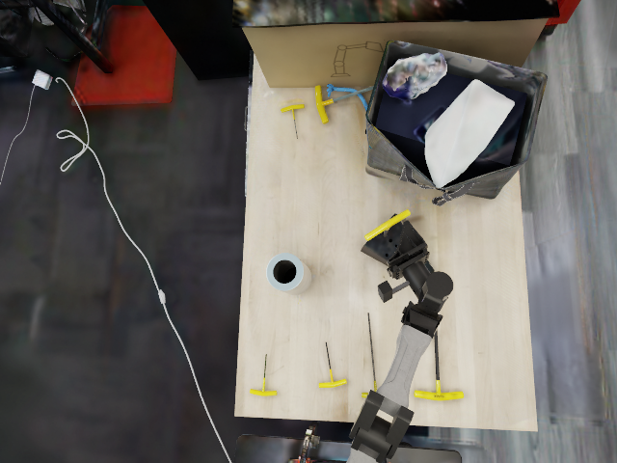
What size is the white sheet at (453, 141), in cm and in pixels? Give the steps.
True size ~ 23.4 cm
Endpoints: (429, 169), (498, 92)
Apparent size = sqrt((498 - 429)**2 + (169 - 92)**2) = 103 px
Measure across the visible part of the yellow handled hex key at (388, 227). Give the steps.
True size ~ 12.6 cm
Endpoints: (368, 241), (410, 212)
Apparent size = sqrt((410 - 368)**2 + (241 - 212)**2) = 51 px
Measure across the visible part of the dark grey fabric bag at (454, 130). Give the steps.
True size ~ 39.7 cm
Endpoints: (366, 110), (531, 148)
Apparent size = sqrt((531 - 366)**2 + (148 - 110)**2) = 169 px
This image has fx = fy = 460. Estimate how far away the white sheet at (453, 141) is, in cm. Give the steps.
Distance from the camera = focal length * true size / apparent size = 460 * 23.4 / 103 = 104.5 cm
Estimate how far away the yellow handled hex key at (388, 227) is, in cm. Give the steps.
Distance from the camera = focal length * true size / apparent size = 460 * 12.6 / 51 = 113.6 cm
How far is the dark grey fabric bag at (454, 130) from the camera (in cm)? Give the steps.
Distance from the camera = focal length * true size / apparent size = 460 * 39.7 / 169 = 108.1 cm
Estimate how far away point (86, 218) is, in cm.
248.7
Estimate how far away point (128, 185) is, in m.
2.49
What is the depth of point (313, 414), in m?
1.27
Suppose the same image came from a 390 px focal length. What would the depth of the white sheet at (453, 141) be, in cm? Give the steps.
Distance from the camera = focal length * true size / apparent size = 390 * 23.4 / 103 = 88.6 cm
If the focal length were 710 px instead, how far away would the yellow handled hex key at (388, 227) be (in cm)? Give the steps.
Distance from the camera = focal length * true size / apparent size = 710 * 12.6 / 51 = 175.4 cm
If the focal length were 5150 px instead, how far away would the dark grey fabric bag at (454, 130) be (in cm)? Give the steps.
Distance from the camera = focal length * true size / apparent size = 5150 * 39.7 / 169 = 1209.8 cm
